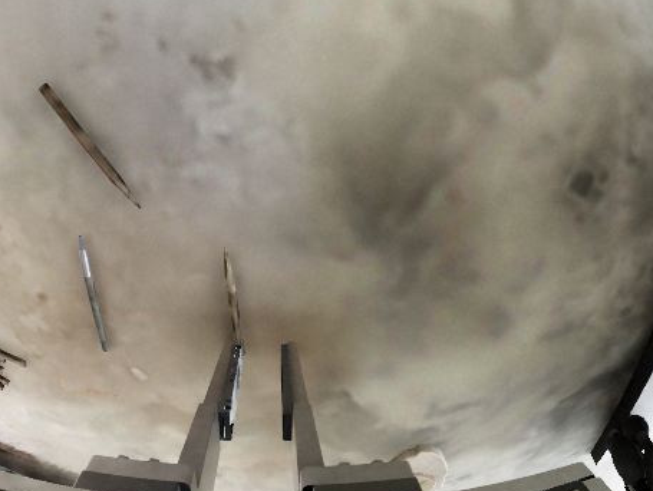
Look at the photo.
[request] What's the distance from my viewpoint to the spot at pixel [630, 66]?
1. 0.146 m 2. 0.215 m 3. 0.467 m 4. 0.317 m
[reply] 1. 0.146 m
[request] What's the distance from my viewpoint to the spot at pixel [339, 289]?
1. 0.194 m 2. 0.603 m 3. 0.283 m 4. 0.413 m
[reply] 1. 0.194 m
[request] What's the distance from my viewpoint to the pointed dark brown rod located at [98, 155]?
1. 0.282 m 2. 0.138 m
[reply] 2. 0.138 m
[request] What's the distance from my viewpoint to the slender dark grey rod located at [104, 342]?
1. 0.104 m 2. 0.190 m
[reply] 2. 0.190 m
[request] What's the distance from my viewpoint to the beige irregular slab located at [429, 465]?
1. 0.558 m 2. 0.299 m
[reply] 2. 0.299 m
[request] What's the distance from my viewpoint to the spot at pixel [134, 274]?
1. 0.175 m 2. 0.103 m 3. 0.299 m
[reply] 1. 0.175 m
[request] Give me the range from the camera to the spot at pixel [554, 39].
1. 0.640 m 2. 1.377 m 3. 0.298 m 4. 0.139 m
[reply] 4. 0.139 m
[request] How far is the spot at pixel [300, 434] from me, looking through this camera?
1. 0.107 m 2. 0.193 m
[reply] 1. 0.107 m
